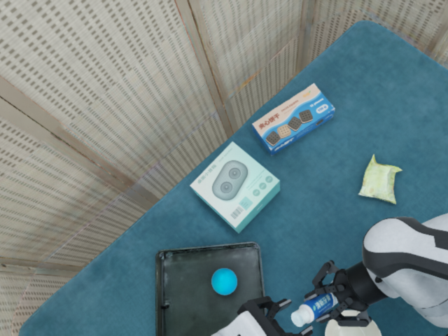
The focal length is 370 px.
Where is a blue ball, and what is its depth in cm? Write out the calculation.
Position in the image: (225, 278)
Opposite edges: (224, 268), (224, 295)
Span in pixels = 295 − 268 = 27 px
Real span ≈ 6.4 cm
Distance = focal length × real span / span in pixels = 370 × 6.4 / 27 = 87.7 cm
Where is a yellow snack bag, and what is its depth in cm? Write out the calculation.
Position in the image: (381, 181)
Opposite edges: (377, 197), (385, 164)
Span in pixels = √((385 − 377)² + (197 − 164)²) = 34 px
Real span ≈ 8.7 cm
Distance = focal length × real span / span in pixels = 370 × 8.7 / 34 = 94.7 cm
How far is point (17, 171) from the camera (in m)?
1.009
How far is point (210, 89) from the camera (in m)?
1.340
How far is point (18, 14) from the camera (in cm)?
70.0
